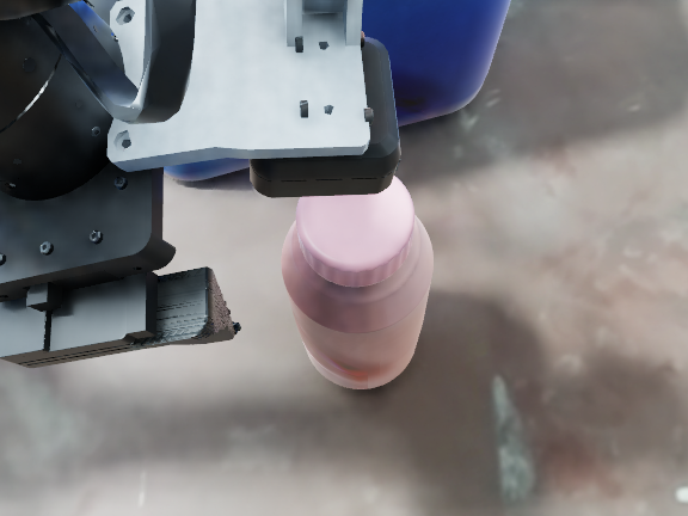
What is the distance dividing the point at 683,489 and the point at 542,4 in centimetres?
37.3

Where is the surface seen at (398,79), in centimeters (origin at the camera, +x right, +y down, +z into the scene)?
(3.5, -11.6, 54.9)

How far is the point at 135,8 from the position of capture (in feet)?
0.773

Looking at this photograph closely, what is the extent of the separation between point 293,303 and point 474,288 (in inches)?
7.42

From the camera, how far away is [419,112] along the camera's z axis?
0.602 metres

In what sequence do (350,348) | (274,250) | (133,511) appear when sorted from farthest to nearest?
(274,250) > (133,511) > (350,348)

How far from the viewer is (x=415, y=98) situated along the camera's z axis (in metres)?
0.580

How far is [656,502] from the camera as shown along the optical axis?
1.728 feet

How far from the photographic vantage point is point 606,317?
57.0 cm

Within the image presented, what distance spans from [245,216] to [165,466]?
7.14 inches

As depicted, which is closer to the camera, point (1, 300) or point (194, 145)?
point (194, 145)

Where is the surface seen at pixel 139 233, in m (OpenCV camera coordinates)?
(-0.054, -0.006, 0.222)

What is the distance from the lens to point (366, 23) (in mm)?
481

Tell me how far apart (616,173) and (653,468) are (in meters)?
0.207

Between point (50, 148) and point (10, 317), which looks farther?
point (10, 317)

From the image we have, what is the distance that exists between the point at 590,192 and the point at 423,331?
15.9cm

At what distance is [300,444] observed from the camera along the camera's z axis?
1.791 feet

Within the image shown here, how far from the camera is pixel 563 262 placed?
58.5cm

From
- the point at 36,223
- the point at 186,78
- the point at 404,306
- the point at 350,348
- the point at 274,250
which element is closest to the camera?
the point at 186,78

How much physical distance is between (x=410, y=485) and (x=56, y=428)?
23.5 centimetres

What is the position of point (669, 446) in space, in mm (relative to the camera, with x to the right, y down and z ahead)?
(207, 120, 539)

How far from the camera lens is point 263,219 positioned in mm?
604

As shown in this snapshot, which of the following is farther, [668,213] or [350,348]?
[668,213]
